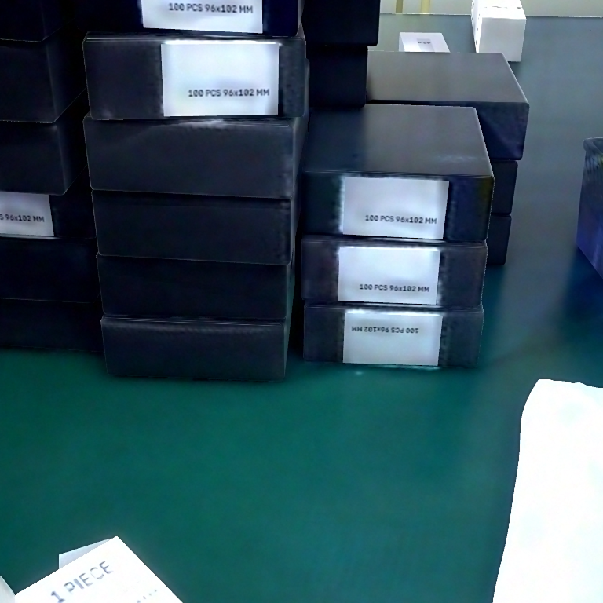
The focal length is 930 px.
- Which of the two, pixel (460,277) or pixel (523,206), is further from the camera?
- pixel (523,206)
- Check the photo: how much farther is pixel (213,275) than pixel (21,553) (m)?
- 0.074 meters
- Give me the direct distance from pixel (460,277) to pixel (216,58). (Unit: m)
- 0.172 meters
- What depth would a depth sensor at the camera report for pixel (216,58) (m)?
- 0.401 meters
